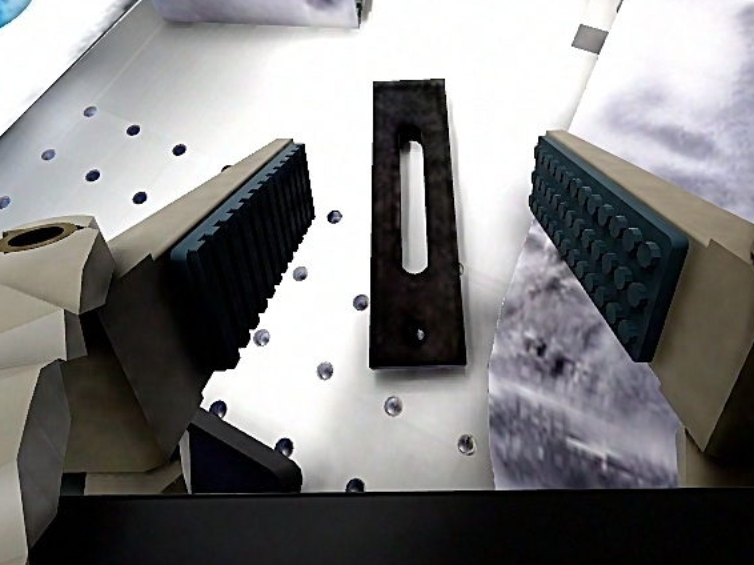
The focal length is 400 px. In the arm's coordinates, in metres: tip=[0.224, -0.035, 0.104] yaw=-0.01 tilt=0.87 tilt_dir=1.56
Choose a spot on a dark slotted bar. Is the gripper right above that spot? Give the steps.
Dark slotted bar: at (412, 115)
Where the gripper would land: (420, 247)
Error right in the image ~ -0.002 m
Error up in the image ~ 0.053 m
Image right, in the arm's axes = (cos(yaw), sin(yaw)) = (cos(-0.01), sin(-0.01)) = (1.000, -0.010)
Image up, in the arm's axes = (-sin(yaw), cos(yaw)) = (0.010, 1.000)
Move = error right * image right + error up * image up = -0.002 * (1.000, -0.010) + 0.053 * (0.010, 1.000) = (-0.001, 0.053) m
New position = tip + move = (0.224, -0.035) + (-0.001, 0.053) = (0.223, 0.018) m
Distance to move = sqrt((-0.001)**2 + 0.053**2) = 0.053 m
Lined up (within 0.02 m)? 0.053 >= 0.02, so no
